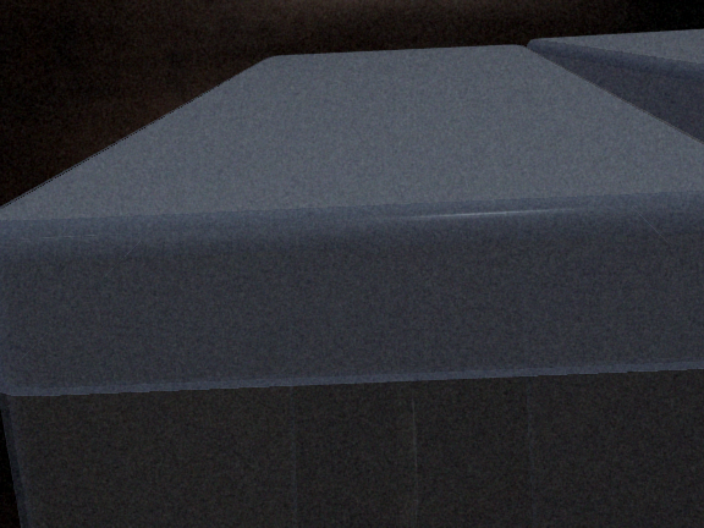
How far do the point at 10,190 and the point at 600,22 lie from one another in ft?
0.712

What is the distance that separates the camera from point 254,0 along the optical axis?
359 millimetres

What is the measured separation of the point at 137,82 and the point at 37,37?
35mm

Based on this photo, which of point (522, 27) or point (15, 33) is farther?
point (522, 27)

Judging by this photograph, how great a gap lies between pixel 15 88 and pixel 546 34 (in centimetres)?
18.6

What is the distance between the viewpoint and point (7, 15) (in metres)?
0.349

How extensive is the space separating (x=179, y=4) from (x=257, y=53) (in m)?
0.030

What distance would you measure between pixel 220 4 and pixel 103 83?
48 millimetres

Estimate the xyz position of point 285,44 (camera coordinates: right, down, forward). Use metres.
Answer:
(-0.023, -0.076, 0.365)

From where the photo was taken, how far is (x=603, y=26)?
38.1cm

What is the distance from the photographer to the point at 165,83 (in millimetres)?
362

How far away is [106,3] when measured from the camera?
1.156ft

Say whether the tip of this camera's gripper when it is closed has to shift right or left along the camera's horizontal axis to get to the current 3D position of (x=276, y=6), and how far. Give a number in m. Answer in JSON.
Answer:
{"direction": "left", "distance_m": 0.032}

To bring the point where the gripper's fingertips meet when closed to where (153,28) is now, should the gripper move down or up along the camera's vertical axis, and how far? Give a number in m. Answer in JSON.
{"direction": "up", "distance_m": 0.108}

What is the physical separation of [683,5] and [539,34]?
5.6 cm

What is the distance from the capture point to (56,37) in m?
0.353

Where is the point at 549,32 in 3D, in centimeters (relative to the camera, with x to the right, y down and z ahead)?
(7.2, -8.4, 37.8)

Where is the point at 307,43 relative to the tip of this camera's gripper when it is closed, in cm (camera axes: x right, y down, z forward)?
(-2.2, -10.5, 25.5)

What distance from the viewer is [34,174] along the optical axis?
1.189 feet

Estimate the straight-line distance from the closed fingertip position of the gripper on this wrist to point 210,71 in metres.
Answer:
0.275

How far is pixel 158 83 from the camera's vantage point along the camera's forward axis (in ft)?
1.185

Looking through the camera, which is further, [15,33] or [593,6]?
[593,6]

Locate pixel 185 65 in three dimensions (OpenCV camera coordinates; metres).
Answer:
(-0.057, -0.068, 0.361)

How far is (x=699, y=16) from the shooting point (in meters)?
0.377
